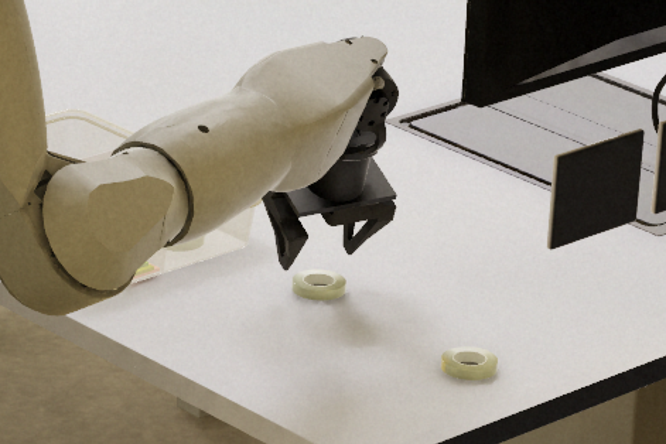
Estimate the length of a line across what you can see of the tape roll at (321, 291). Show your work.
True size ≈ 5.3 cm
Edge pixels: (291, 285), (346, 285)
Apparent size = 346 - 291 = 55 px
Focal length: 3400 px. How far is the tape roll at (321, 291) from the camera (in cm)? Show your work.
Distance from the camera = focal length * true size / apparent size = 3400 * 5.3 / 55 = 327.6 cm
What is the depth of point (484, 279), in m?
3.309
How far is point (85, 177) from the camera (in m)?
2.733
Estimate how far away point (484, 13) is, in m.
2.953
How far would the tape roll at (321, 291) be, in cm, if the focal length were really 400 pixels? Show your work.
Distance from the camera = focal length * true size / apparent size = 400 * 5.3 / 55 = 38.5 cm
